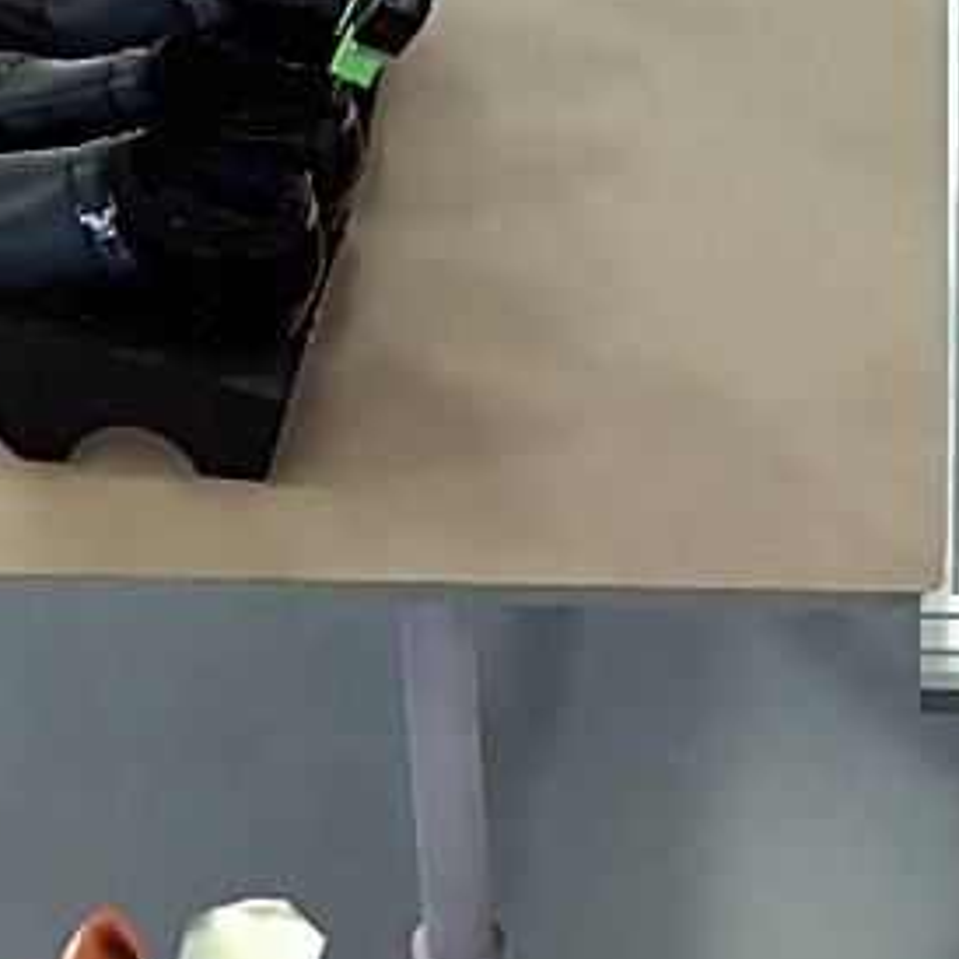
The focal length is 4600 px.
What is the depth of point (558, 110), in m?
2.911
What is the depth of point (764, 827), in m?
3.647
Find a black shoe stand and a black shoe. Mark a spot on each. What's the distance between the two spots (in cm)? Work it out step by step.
Black shoe stand: pixel (113, 376), depth ≈ 261.6 cm
Black shoe: pixel (236, 260), depth ≈ 258.1 cm
Difference in the image plane ≈ 9.8 cm
Depth difference = 261.6 - 258.1 = 3.5 cm
Distance = √(difference in the image plane² + depth difference²) = √(9.8² + 3.5²) = 10.4 cm
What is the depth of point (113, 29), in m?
2.757
